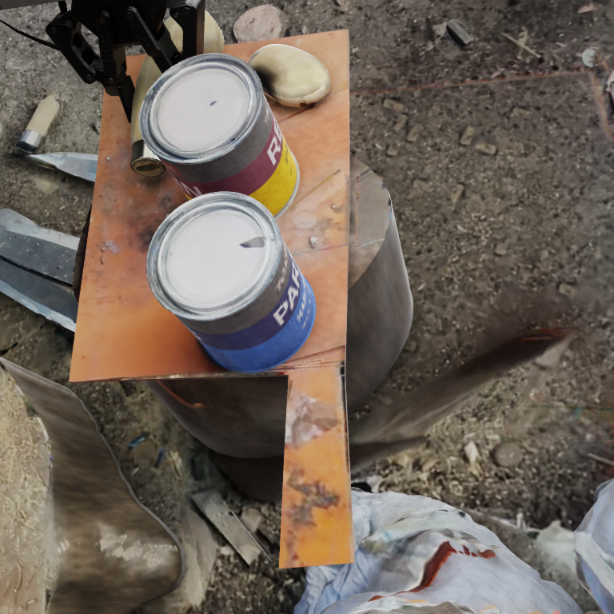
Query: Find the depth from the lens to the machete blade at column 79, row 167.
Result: 1.125 m
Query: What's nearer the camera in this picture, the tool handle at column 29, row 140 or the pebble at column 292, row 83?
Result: The pebble
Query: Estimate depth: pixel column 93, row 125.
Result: 1.158 m
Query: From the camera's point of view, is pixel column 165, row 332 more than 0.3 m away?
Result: Yes
